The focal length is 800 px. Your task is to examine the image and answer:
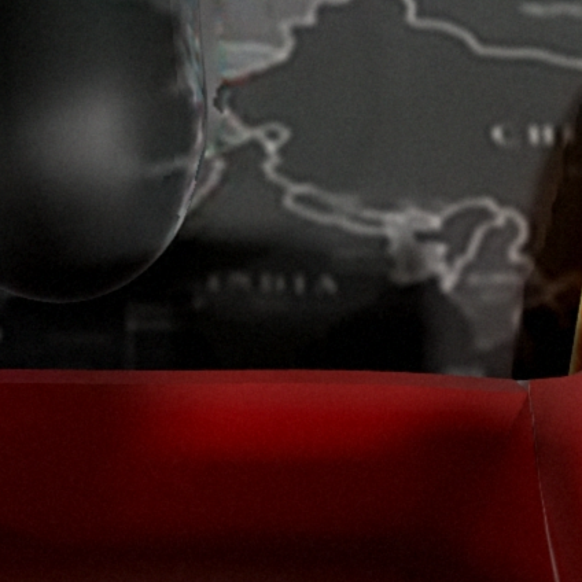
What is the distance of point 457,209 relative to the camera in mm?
172

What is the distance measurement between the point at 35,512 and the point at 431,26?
0.411 feet

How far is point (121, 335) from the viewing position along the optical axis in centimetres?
15.7

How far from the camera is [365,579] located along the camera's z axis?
0.129 m

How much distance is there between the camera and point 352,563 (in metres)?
0.130

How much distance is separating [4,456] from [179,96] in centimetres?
6.4

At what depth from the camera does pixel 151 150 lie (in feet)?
0.420

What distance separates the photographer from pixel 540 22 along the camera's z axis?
17.8 centimetres

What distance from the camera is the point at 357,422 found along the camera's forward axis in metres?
0.104

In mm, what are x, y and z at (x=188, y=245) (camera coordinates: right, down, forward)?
(-21, -9, 160)

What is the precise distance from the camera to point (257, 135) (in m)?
0.165

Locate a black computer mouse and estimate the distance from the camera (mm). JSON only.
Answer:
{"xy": [74, 148], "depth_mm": 122}

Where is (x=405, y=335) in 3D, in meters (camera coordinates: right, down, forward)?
(0.021, 0.008, 0.168)
